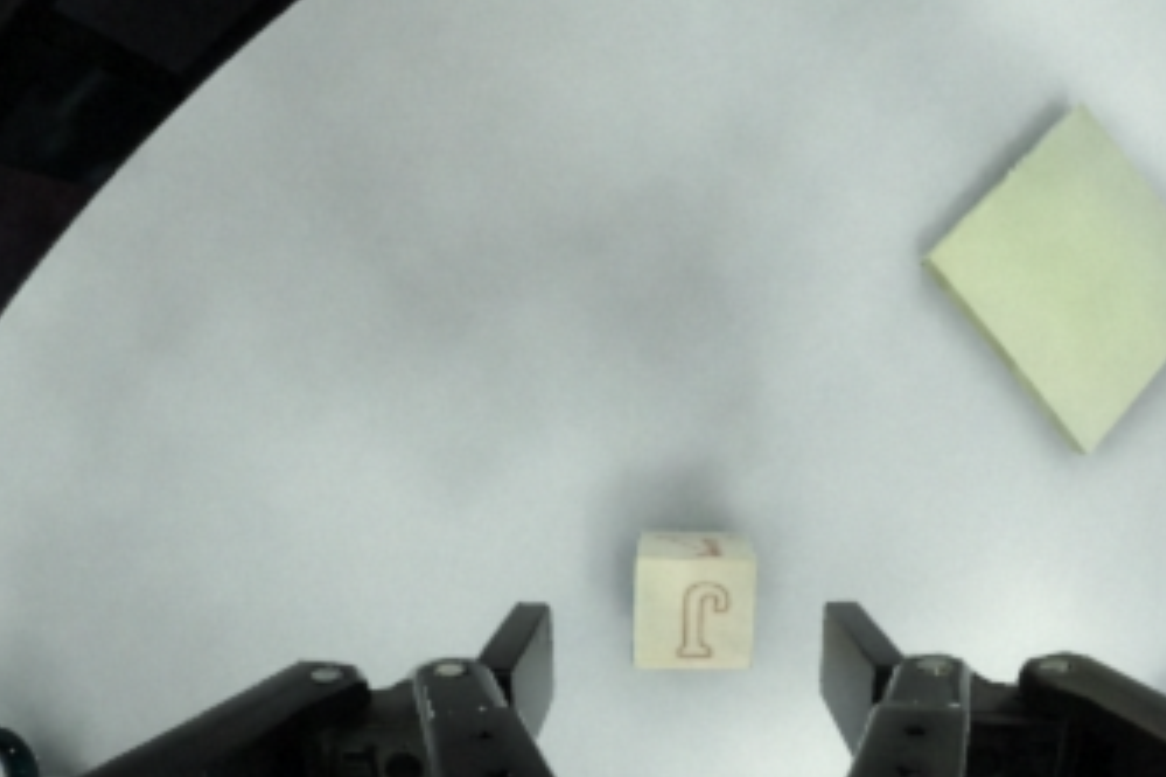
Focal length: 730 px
**Question:** Tell me how wide the wooden letter cube is.
**Answer:** 30 mm

**Question:** Tell me the distance from the viewpoint to the yellow sticky notes at [1052, 302].
**Answer:** 190 mm

**Question:** Checking: how far is the wooden letter cube from my camera right now?
**Answer:** 170 mm

